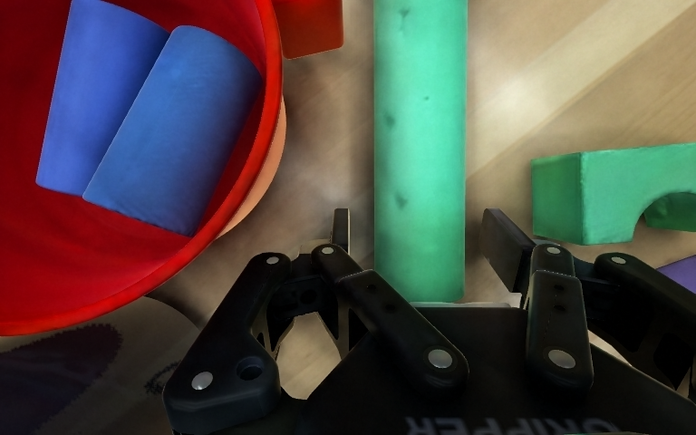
The blue block at pixel (207, 123) lies at roughly 5.0 in from the camera.
The spot at (234, 297) lies at roughly 3.7 in from the camera.
The green arch block at pixel (661, 188) lies at roughly 5.2 in from the camera.
The spot at (156, 120) lies at roughly 4.7 in from the camera.
The spot at (440, 323) lies at roughly 3.5 in from the camera.
The spot at (633, 23) lies at roughly 6.5 in from the camera.
